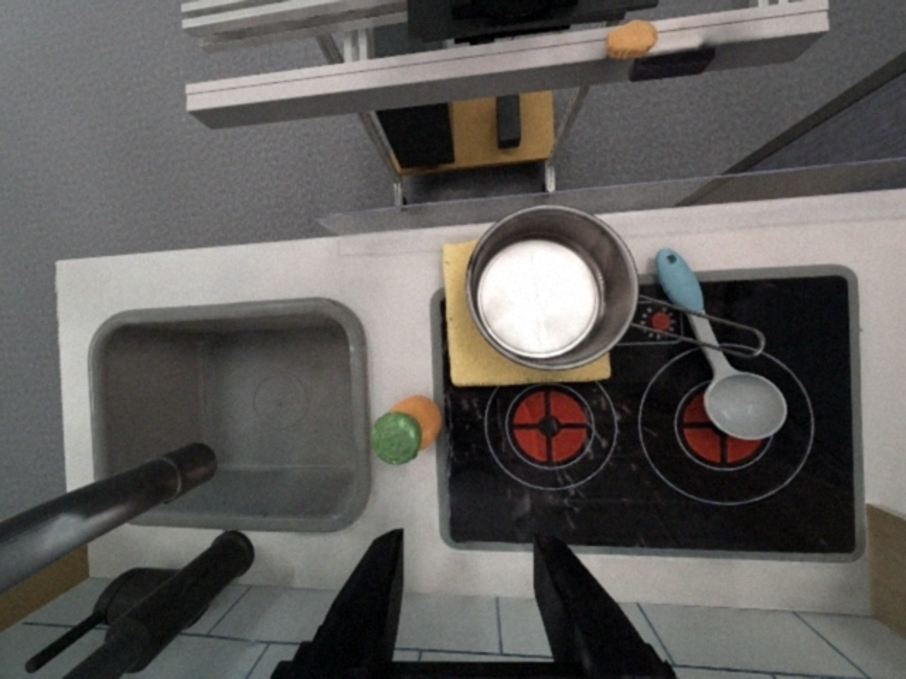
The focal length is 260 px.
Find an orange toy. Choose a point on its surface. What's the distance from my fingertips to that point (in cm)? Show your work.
Where the fingertips would meet: pixel (468, 556), depth ≈ 10.5 cm
Orange toy: pixel (415, 413), depth ≈ 17.1 cm
Forward = object depth − fingertip depth = 17.1 − 10.5 = 6.6 cm
Right of the fingertips ≈ -3.1 cm
Down from the fingertips ≈ -3.9 cm
Straight-line distance = √(forward² + right² + down²) = √(6.6² + (-3.1)² + (-3.9)²) = 8.3 cm
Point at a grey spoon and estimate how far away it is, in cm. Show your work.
Location: (756, 396)
Opposite edges: (716, 426), (749, 373)
Span in pixels = √((749 − 716)² + (426 − 373)²) = 62 px
Actual span ≈ 3.9 cm
Distance = focal length × actual span / span in pixels = 260 × 3.9 / 62 = 16.4 cm
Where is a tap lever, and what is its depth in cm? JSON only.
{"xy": [74, 633], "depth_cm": 15.5}
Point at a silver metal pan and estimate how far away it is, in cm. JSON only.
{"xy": [524, 300], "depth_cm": 17.6}
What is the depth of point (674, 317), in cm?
17.8
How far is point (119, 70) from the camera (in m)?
0.942
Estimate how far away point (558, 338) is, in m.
0.173
